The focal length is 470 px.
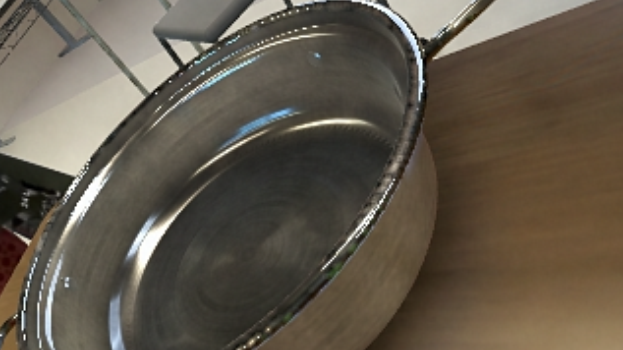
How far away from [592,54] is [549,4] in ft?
4.431

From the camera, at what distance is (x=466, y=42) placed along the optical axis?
1401 mm

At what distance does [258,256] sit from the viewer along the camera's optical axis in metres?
0.113

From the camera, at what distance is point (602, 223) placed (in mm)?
85

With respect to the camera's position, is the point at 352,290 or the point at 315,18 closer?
the point at 352,290

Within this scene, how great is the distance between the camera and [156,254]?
0.135 meters

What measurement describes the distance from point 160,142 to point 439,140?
75 millimetres

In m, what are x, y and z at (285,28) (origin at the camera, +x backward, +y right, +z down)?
(-0.123, -0.009, -0.033)

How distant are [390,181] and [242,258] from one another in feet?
0.193

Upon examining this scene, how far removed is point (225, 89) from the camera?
0.449 ft

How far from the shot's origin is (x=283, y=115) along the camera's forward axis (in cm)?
14.1

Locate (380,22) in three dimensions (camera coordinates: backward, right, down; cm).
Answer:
(-9.7, 0.9, -2.5)

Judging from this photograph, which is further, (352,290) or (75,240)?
(75,240)

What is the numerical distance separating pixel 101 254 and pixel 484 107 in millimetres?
101

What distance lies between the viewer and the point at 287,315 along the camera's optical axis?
0.194ft

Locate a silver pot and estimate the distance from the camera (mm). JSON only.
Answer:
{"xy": [238, 181], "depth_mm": 139}

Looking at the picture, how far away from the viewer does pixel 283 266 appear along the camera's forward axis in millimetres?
107
